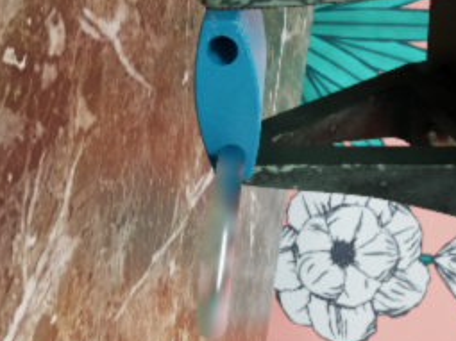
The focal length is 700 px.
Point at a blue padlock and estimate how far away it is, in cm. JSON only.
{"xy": [228, 138], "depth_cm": 15.0}
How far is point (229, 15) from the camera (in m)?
0.140
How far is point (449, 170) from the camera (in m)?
0.157
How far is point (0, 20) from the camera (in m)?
0.224
